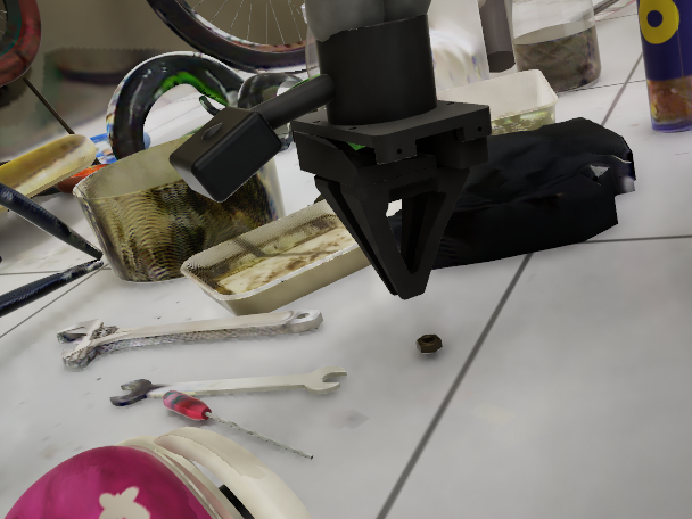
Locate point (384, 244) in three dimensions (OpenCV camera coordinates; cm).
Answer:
(2.0, -0.8, 41.7)

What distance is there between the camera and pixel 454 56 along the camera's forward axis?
39.81 inches

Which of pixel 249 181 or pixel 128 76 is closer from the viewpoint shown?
pixel 249 181

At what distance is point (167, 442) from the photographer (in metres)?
0.230

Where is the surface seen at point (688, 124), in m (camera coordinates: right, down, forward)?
(0.289, -0.114, 0.688)

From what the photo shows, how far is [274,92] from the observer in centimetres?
110.1

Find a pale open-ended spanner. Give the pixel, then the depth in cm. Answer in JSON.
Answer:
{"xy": [311, 379], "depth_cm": 45.8}

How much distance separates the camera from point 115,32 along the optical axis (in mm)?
1561

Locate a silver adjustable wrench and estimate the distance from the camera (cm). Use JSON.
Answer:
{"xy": [85, 352], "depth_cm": 56.4}

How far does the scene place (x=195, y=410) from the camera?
1.479 ft

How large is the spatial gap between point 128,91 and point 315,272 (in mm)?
655

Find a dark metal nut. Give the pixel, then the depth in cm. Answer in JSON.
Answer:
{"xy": [428, 340], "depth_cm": 46.3}

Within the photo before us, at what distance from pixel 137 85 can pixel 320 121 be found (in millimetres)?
771

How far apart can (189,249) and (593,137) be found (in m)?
0.337

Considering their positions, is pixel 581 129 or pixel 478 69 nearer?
pixel 581 129

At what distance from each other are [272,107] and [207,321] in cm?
21.8

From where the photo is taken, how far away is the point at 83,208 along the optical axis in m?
0.687

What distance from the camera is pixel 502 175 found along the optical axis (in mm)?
607

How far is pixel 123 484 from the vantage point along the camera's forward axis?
0.712 ft

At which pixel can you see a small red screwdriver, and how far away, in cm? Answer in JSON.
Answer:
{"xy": [180, 401], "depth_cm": 46.1}

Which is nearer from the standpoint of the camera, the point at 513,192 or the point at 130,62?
the point at 513,192
